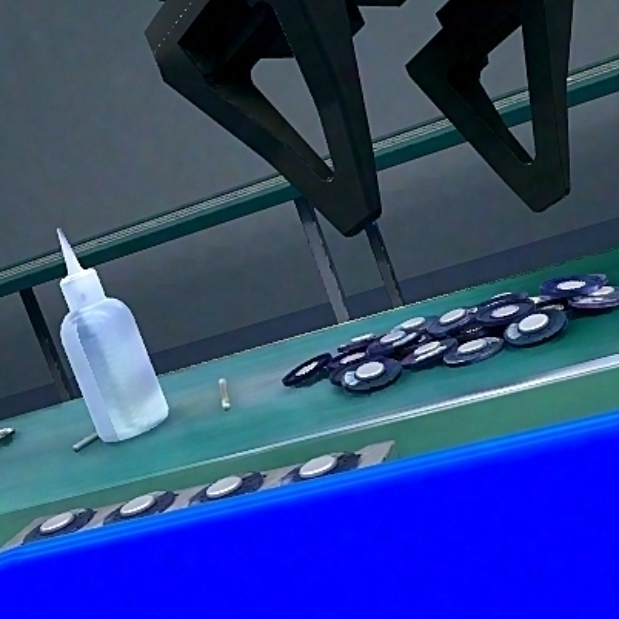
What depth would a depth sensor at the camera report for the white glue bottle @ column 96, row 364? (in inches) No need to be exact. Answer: 28 inches or so.
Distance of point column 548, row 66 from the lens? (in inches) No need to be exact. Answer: Depth: 13 inches.
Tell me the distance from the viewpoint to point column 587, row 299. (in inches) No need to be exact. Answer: Close to 24 inches.
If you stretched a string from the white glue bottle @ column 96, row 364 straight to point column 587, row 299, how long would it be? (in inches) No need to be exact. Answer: Around 13 inches, point to point.
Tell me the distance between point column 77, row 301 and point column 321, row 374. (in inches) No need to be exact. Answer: roughly 7 inches
